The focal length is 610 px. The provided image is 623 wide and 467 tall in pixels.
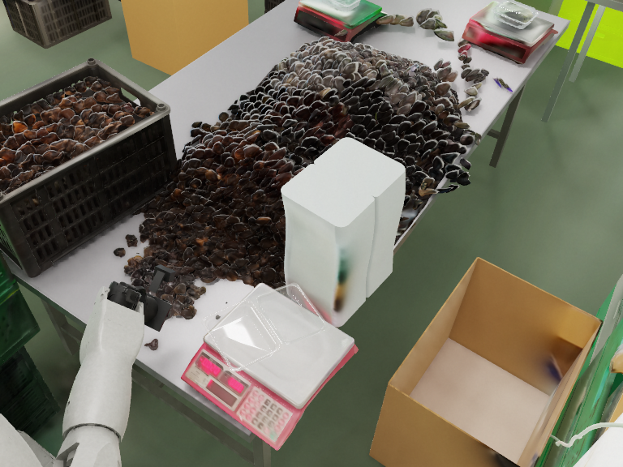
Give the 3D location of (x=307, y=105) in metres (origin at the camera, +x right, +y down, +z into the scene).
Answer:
(-0.013, -0.438, 2.087)

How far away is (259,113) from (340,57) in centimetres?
34.6

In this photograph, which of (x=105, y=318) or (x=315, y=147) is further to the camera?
(x=315, y=147)

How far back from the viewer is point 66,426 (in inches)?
39.61

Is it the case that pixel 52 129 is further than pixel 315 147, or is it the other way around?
pixel 315 147

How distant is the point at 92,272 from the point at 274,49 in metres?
1.283

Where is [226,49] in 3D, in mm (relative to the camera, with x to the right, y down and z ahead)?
(-350, -758, 2515)

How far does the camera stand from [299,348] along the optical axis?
1453 mm

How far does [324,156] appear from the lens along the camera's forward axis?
1476 mm

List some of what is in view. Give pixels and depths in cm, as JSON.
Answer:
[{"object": "clear plastic clamshell container", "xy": [237, 344], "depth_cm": 144.8}, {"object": "scale", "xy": [526, 43], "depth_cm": 245.2}, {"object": "dark plastic crate", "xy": [12, 219], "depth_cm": 153.4}, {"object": "open carton", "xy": [514, 351], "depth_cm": 237.3}]

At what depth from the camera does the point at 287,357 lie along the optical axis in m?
1.435

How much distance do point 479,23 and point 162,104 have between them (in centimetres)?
146.5

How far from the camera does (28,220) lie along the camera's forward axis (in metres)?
1.588

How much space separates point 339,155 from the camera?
148.2cm

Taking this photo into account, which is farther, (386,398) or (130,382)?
(386,398)

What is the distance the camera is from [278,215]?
1.769m

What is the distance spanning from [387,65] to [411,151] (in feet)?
1.361

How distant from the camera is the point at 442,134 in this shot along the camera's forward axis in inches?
82.61
